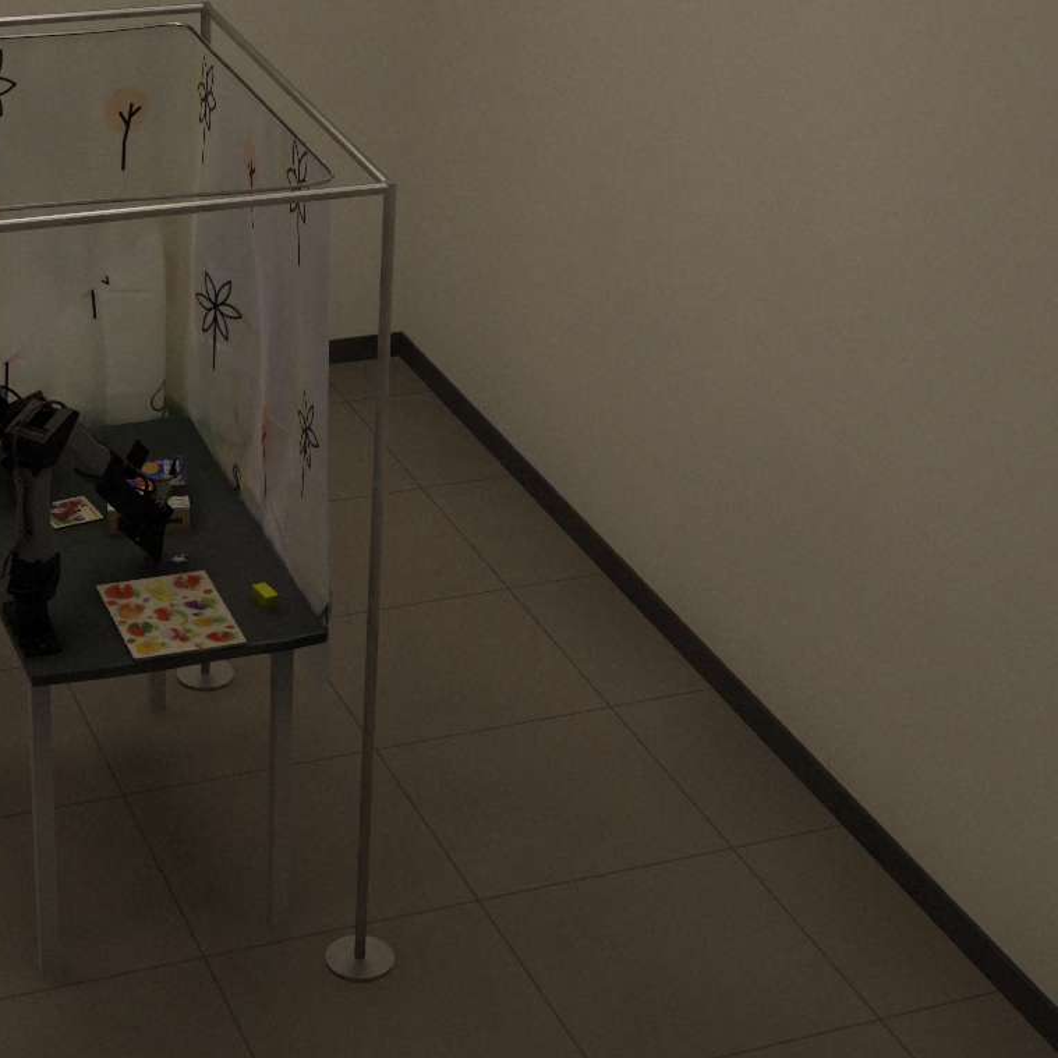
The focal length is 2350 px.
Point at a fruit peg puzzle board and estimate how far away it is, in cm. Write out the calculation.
Position in the image: (127, 639)
Edge pixels: (114, 623), (225, 607)
Apparent size = √((225 − 114)² + (623 − 607)²) = 112 px
Physical size ≈ 21.7 cm
Distance from the camera = focal length × physical size / apparent size = 2350 × 21.7 / 112 = 455.3 cm
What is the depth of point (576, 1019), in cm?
460.5
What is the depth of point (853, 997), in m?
4.690
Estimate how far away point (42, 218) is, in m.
3.772
